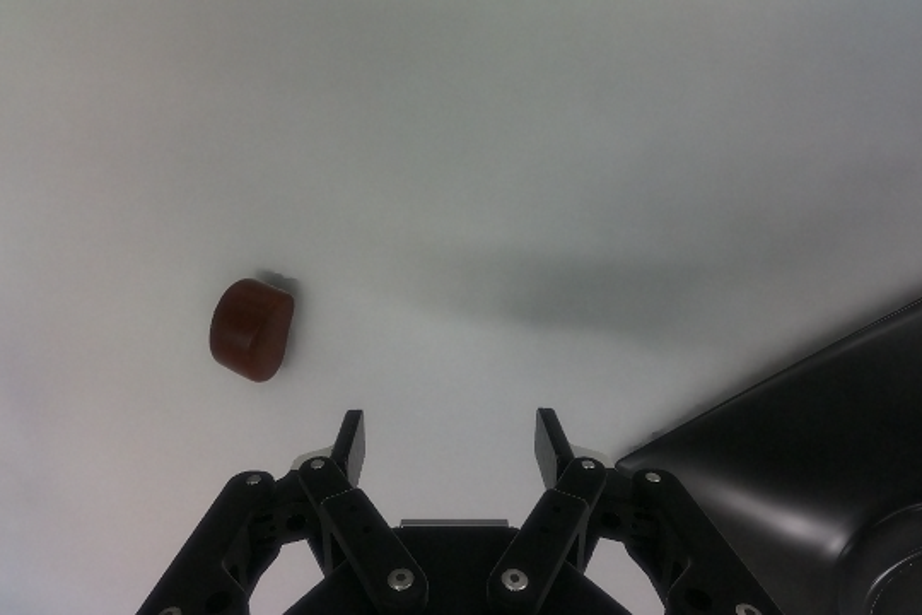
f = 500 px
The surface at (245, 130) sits 22.3 centimetres from the gripper's fingertips.
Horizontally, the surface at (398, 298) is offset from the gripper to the left.
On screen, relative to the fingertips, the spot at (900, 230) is higher.
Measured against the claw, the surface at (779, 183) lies right.
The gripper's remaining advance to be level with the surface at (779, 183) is 5.5 centimetres.
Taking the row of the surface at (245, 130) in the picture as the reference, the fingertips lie below it.
